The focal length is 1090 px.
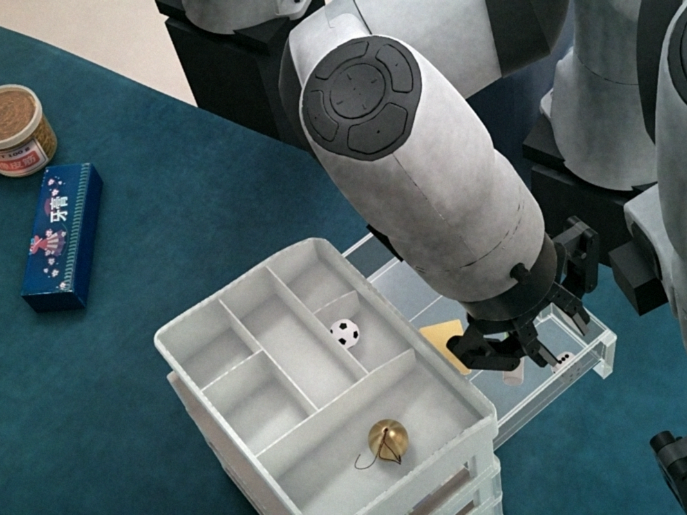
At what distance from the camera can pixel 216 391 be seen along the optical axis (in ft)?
2.587

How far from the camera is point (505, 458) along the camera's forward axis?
0.971 m

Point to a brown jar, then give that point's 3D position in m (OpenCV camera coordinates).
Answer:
[31,157], at (-0.346, -0.111, 1.211)

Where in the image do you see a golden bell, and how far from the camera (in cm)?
(387, 444), 76.1 cm

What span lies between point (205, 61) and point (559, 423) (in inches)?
25.80

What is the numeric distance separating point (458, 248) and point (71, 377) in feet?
1.875

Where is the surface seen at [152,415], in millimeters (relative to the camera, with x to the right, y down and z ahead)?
(-183, 151, 1046)

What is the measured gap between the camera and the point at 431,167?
575 millimetres

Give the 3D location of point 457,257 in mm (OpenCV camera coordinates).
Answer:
(67, 0, 642)

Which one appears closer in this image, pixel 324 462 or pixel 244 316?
pixel 324 462

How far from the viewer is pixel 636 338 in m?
1.015

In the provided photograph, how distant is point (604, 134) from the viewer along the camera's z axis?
1.043 metres

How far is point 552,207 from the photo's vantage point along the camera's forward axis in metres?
1.172

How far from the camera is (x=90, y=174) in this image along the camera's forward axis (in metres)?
1.172

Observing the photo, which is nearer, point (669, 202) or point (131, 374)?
point (669, 202)

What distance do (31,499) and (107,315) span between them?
0.651 ft

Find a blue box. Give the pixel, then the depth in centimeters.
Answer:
(62,283), 110.1 centimeters

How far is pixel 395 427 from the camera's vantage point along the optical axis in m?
0.767

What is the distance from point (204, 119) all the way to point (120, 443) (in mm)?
394

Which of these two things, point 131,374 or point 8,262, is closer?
point 131,374
